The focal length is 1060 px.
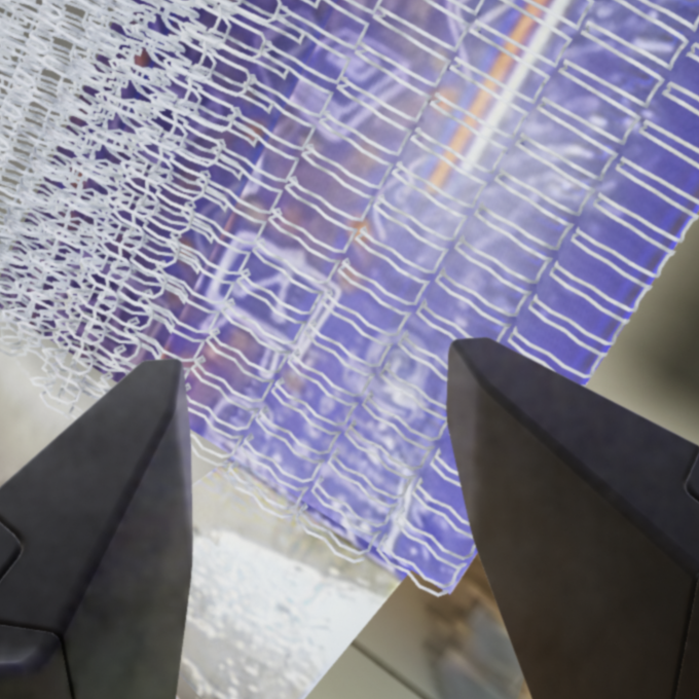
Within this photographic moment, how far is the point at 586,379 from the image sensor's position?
0.228m

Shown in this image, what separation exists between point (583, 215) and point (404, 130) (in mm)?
43

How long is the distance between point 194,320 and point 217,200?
3.1 centimetres

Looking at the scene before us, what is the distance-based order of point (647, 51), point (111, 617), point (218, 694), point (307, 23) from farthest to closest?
1. point (218, 694)
2. point (307, 23)
3. point (647, 51)
4. point (111, 617)

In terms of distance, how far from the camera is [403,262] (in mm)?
239

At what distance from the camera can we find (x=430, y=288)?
0.238 meters

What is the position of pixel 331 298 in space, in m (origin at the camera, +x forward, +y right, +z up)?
(0.239, -0.004, 0.011)

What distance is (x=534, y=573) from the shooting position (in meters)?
0.089

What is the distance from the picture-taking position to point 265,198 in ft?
0.820

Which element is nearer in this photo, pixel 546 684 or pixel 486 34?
pixel 546 684

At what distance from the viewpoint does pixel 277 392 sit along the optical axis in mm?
256

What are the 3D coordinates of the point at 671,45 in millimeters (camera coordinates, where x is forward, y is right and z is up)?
(213, 64, 61)

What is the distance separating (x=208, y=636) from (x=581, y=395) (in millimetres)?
204

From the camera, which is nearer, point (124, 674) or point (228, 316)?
point (124, 674)

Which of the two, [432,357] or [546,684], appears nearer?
[546,684]

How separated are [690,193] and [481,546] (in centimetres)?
13.6

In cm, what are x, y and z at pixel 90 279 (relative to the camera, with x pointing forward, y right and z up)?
(24.8, -6.0, 1.6)

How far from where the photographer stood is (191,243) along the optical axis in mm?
259

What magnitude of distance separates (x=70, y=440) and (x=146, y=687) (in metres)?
0.021

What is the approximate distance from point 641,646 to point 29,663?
4.0 cm

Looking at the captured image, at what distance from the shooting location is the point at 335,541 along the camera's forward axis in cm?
24.6

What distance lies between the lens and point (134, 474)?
7.9cm

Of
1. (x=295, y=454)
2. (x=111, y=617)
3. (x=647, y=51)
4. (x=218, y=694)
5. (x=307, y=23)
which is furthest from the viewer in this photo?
(x=218, y=694)
